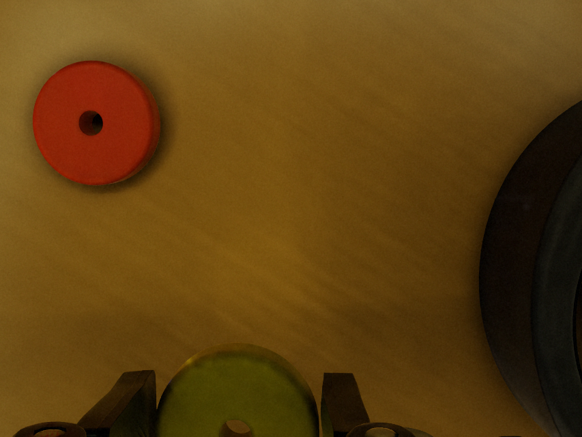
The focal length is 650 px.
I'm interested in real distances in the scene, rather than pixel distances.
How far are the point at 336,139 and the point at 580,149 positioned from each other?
73 millimetres

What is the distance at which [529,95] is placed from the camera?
199 mm

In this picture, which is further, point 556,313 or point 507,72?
point 507,72

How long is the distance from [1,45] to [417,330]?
0.515ft

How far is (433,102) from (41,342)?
0.145 meters

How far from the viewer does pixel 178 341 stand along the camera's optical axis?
0.678 ft

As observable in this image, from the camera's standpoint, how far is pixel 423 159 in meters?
0.201

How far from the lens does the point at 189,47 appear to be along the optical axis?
0.659 ft

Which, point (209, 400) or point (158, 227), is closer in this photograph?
point (209, 400)

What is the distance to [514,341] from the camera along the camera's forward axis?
0.566 ft

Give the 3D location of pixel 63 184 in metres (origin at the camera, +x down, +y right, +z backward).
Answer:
(-0.011, -0.071, -0.205)

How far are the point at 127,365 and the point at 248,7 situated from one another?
11.8 cm

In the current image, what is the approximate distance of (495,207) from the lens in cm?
19.7

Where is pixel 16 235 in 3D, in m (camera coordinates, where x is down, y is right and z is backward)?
(0.005, -0.087, -0.206)

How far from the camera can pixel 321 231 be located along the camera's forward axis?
20.3 centimetres

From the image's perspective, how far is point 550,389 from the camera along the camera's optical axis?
0.156 meters

